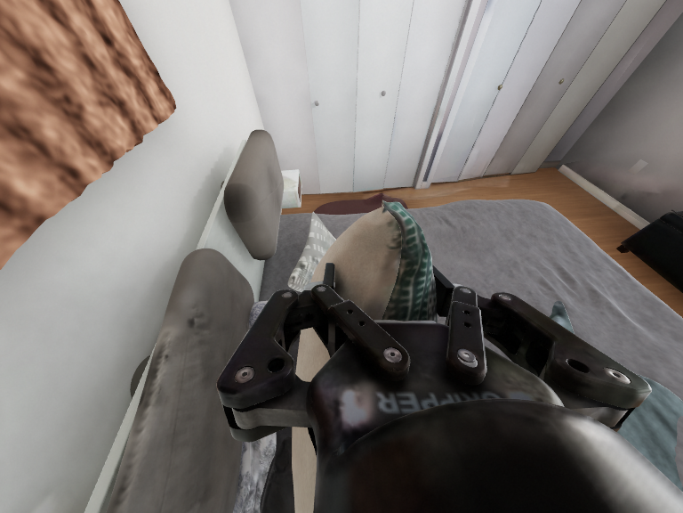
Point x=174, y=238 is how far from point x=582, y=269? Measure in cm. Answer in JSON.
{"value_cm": 198.7}
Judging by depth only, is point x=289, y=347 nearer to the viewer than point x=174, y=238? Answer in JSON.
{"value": true}
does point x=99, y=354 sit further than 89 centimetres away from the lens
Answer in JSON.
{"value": false}
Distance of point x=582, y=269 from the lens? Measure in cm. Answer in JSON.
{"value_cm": 118.2}
